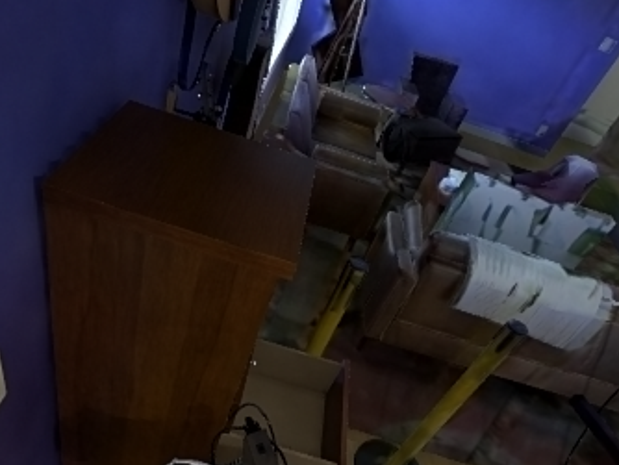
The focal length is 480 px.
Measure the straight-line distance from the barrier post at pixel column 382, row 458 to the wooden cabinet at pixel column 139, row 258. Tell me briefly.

I'd say 1865mm.

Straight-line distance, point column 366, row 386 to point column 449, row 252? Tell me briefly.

The distance is about 816mm.

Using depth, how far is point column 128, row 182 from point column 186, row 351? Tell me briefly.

Roughly 321mm in a straight line.

